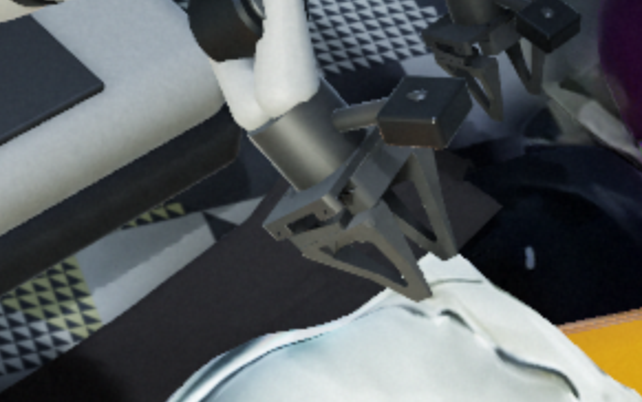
Query: How far is point [616, 113] away from point [159, 319], in metres? A rough figure will do.
Result: 0.5
Query: I'm wondering how far point [537, 334] is from point [634, 202]. (in metres) A rough figure will do.
Result: 0.7
Query: closest to cam between point [616, 113] and point [197, 32]?
Result: point [197, 32]
Query: Compare point [537, 334] with point [610, 82]: which one is closer to the camera?
Result: point [537, 334]
Query: Is point [634, 202] less than 1 metre away from where the picture was taken? Answer yes or no.
Result: No.
Query: How far is point [159, 319] from where the picture was taken, in metres? A rough figure will do.
Result: 1.9
Query: I want to know how far point [429, 374] is from the camera. (in metres) A rough figure will do.
Result: 1.3
